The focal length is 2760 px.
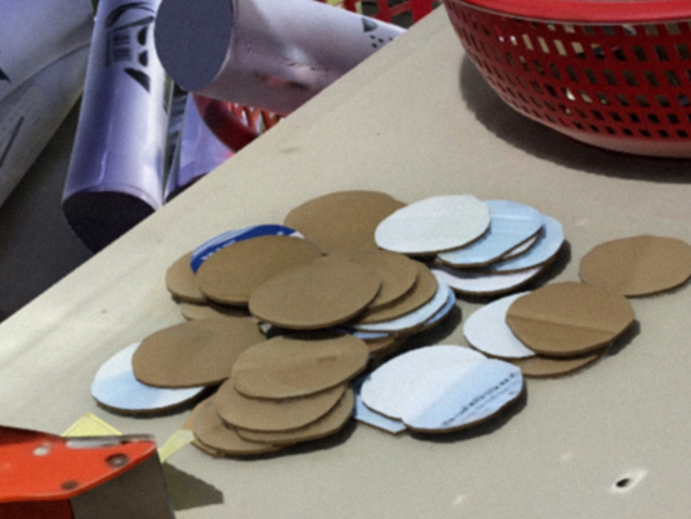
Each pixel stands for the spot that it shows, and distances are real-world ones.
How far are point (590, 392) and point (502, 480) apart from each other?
68mm

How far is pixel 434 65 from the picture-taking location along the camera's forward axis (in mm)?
1383

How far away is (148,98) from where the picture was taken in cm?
192.5

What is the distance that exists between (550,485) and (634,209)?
0.722 feet

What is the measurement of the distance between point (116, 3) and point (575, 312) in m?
0.965

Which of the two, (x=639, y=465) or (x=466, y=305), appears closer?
(x=639, y=465)

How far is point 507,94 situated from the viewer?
126.0 cm

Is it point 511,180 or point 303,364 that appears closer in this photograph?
point 303,364

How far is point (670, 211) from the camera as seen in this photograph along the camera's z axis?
47.55 inches

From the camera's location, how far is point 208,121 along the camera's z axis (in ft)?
5.308

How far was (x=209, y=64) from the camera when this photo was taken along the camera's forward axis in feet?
4.942

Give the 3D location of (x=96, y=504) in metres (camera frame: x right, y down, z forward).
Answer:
(-0.092, 0.090, 1.017)

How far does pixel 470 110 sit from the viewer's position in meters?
1.330

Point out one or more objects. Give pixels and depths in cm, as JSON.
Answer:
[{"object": "red plastic basket", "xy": [492, 1], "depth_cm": 119.5}, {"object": "pale blue cardboard disc", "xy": [550, 240], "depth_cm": 117.7}, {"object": "brown cardboard disc", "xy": [560, 329], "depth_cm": 111.5}]

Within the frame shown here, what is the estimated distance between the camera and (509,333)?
1123mm

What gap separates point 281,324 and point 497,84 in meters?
0.197

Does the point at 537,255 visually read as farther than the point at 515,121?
No

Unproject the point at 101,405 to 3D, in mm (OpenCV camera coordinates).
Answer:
(-100, 60, 1130)
